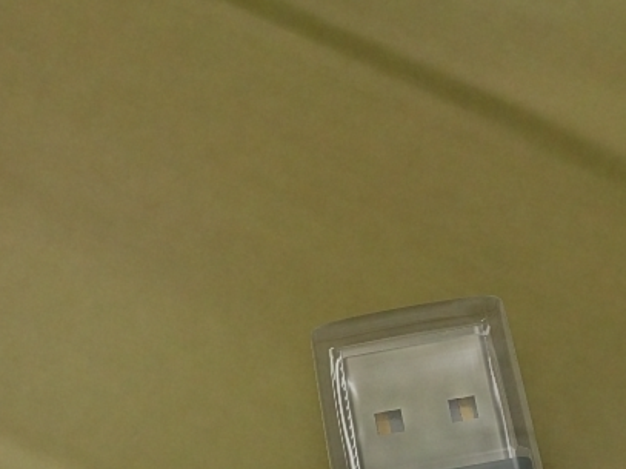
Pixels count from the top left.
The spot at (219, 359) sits 119mm from the camera.
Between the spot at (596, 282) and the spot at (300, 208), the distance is 28mm.
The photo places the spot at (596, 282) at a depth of 119mm.
